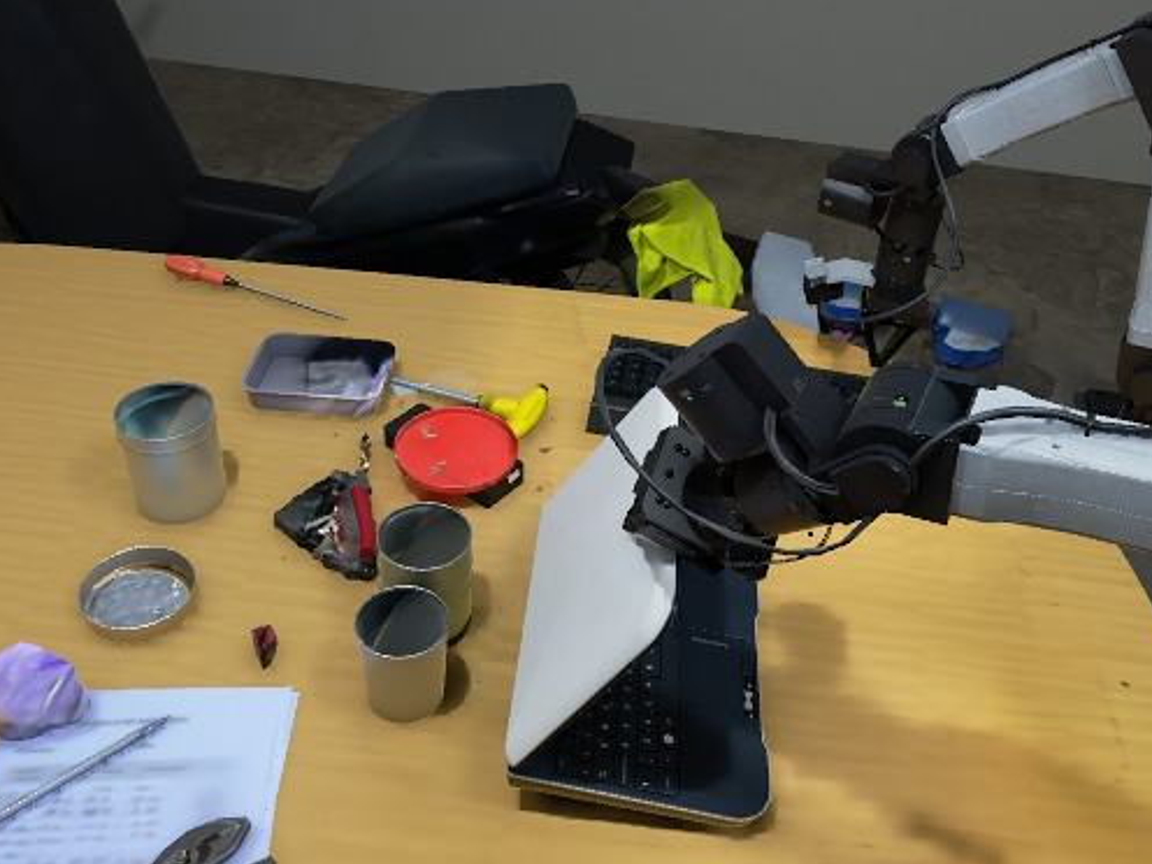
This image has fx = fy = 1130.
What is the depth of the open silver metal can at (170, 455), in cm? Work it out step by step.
Physical size: about 13.2 cm
Opposite edges: (158, 381), (182, 524)
Size in pixels = sqrt((182 - 158)^2 + (524 - 381)^2) = 145 px
Depth = focal length * physical size / size in pixels = 1130 * 13.2 / 145 = 102.9 cm
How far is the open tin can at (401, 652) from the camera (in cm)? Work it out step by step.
Physical size: about 10.5 cm
Opposite edges: (401, 585), (401, 721)
Size in pixels = 721 - 585 = 136 px
Depth = focal length * physical size / size in pixels = 1130 * 10.5 / 136 = 87.2 cm
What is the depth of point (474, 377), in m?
1.245
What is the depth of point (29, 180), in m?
1.938
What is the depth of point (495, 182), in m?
1.838
